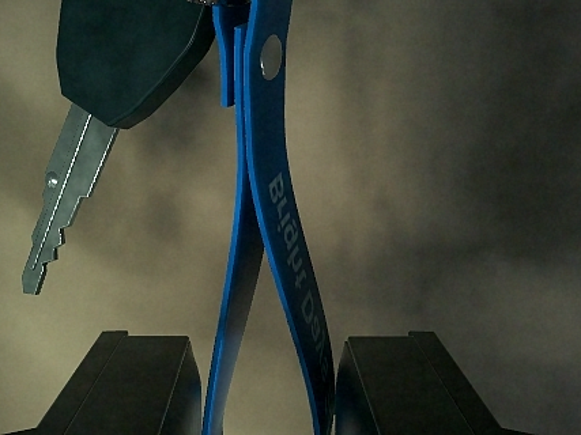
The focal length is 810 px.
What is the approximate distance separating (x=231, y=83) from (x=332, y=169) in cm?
6.3

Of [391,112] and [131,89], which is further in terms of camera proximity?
[391,112]

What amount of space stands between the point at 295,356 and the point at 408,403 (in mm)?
84

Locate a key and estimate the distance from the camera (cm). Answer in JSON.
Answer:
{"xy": [124, 45], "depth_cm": 12.2}

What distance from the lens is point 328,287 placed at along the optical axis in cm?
18.3

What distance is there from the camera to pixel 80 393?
0.359 ft

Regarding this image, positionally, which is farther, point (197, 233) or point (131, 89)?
point (197, 233)

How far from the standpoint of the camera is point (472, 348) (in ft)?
0.625

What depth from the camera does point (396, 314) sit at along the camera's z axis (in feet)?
0.612

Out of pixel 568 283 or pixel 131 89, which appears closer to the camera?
pixel 131 89

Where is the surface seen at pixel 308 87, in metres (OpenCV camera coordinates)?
(0.004, -0.027, 0.167)

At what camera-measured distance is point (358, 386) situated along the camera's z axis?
4.56 inches

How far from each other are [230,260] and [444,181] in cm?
7.1

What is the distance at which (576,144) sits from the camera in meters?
0.174

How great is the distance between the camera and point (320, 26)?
163mm

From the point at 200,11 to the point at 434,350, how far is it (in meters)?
0.064

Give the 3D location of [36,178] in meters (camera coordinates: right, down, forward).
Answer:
(-0.055, -0.008, 0.171)

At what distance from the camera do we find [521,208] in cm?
17.9
